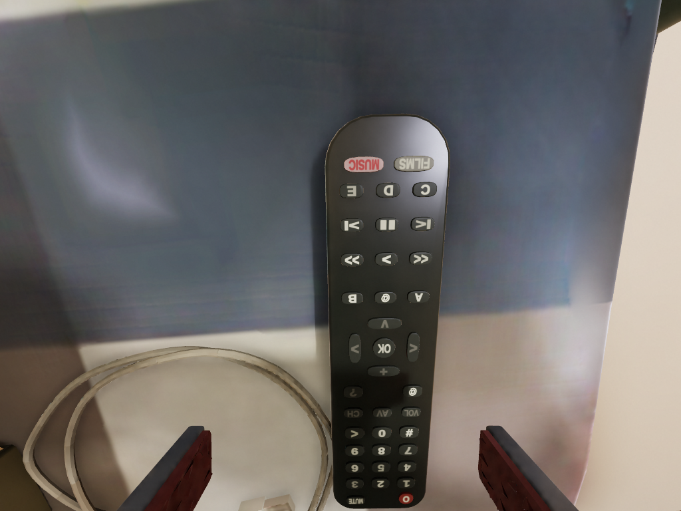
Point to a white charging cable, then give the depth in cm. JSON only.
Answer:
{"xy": [83, 500], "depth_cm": 15.5}

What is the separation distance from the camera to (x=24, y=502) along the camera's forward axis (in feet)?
0.499

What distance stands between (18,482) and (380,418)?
0.237 m

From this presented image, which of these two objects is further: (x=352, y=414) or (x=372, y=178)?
(x=352, y=414)

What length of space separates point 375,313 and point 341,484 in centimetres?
10.8

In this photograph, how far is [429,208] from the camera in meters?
0.098

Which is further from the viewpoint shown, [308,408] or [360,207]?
[308,408]

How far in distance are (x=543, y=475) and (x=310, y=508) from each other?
16.8 cm

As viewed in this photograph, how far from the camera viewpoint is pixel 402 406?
121 millimetres

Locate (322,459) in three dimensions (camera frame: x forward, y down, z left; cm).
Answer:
(14.9, 12.9, 1.1)

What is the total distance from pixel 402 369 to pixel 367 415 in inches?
1.28

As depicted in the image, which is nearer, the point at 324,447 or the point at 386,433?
the point at 386,433

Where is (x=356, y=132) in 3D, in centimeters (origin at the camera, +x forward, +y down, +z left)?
(9.1, -4.8, -0.6)

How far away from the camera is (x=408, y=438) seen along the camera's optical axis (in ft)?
0.413

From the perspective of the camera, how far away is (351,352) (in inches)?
4.43

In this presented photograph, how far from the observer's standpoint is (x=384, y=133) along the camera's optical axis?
91 mm

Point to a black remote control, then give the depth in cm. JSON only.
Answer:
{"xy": [376, 294], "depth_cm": 10.6}

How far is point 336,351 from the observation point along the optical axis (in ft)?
0.373

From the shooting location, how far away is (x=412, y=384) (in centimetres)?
11.8
